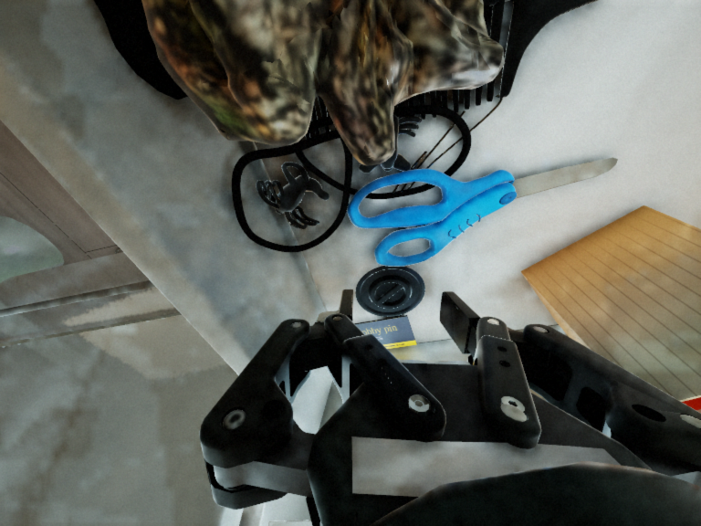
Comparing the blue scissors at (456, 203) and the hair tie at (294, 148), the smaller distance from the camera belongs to the hair tie.
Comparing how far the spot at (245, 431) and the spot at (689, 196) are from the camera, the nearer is the spot at (245, 431).
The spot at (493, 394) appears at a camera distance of 0.07 m.
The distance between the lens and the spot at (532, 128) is 0.12 m.
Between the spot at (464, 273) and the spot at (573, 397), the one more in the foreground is the spot at (573, 397).
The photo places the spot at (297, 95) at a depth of 0.07 m.
